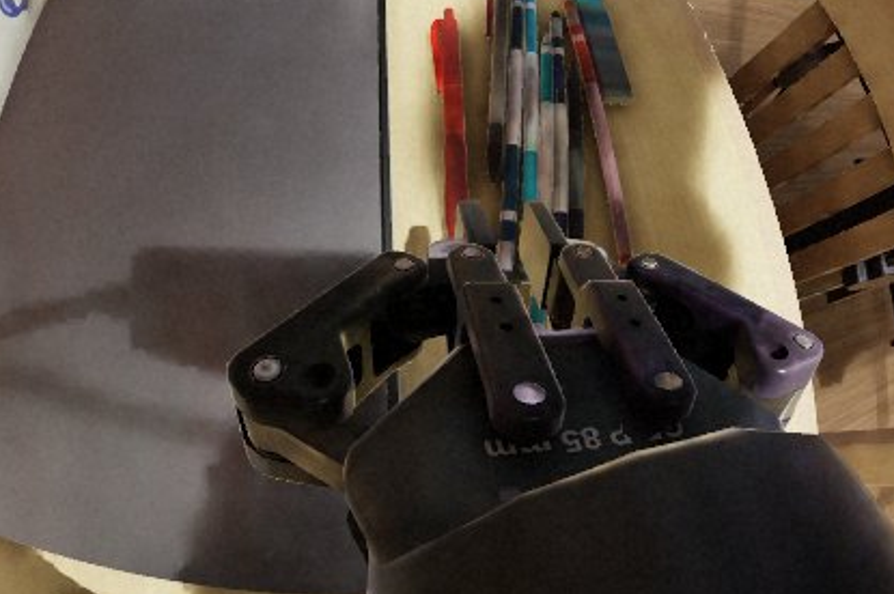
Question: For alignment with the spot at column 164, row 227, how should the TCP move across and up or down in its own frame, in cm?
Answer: left 13.9cm, down 1.1cm

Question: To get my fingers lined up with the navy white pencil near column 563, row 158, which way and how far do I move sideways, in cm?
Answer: right 4.2cm

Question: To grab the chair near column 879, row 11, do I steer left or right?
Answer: right

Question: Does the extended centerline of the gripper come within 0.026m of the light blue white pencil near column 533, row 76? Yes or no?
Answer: no

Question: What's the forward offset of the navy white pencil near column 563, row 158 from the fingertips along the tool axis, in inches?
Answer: 2.6in

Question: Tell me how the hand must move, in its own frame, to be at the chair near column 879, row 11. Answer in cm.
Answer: right 26.8cm, up 11.6cm, forward 7.6cm

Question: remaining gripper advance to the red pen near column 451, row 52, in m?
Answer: 0.102m

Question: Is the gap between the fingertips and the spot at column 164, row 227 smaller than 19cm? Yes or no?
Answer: yes

